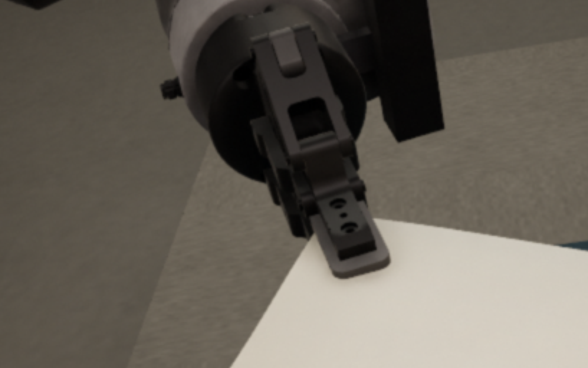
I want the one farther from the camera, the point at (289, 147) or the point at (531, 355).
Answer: The point at (289, 147).
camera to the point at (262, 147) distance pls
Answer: 454 millimetres.
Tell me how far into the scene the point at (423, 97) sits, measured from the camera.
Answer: 529 millimetres.
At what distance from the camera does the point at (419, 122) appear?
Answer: 536 millimetres.
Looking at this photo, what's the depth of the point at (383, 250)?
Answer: 386 millimetres.
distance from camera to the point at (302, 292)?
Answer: 380 millimetres.
